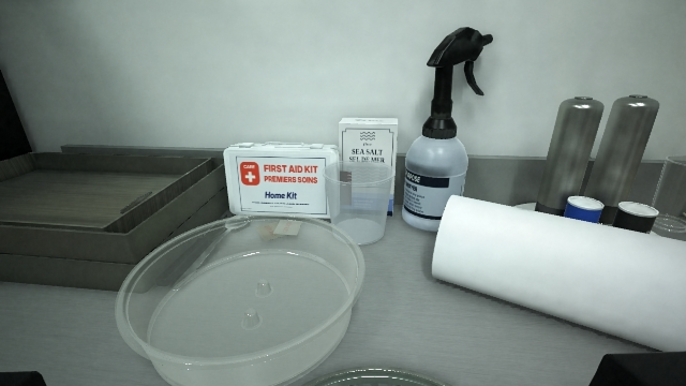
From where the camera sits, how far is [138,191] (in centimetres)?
59.2

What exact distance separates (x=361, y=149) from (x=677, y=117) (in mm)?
525

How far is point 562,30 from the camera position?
518 millimetres

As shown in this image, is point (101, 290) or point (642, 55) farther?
point (642, 55)

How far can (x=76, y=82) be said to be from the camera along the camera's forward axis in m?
0.662

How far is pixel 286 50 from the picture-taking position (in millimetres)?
585

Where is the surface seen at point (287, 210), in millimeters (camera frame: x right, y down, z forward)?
(-99, 32, 593)

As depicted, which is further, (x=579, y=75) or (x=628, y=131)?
(x=579, y=75)

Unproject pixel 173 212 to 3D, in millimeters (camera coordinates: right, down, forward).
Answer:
(-246, 29, 476)

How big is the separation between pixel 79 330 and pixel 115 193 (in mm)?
288

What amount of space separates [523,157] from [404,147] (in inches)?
8.42

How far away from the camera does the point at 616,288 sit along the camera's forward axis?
32.1 cm

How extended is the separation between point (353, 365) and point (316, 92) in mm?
457

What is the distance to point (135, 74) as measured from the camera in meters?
0.639

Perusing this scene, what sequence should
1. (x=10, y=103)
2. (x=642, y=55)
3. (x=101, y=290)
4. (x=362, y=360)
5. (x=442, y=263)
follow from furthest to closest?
(x=10, y=103) → (x=642, y=55) → (x=101, y=290) → (x=442, y=263) → (x=362, y=360)

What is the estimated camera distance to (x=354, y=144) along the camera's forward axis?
22.11 inches

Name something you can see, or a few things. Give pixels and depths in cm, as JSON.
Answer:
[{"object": "paper towel roll", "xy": [487, 251], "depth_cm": 37.5}, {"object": "clear container", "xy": [291, 283], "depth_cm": 43.0}, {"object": "sea salt box", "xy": [374, 142], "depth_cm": 55.5}, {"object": "clear cup", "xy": [363, 190], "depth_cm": 47.2}, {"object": "tall silver cylinder", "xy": [577, 143], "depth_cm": 44.5}, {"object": "spray bottle", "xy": [446, 154], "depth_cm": 50.4}]

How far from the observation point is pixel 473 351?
336 mm
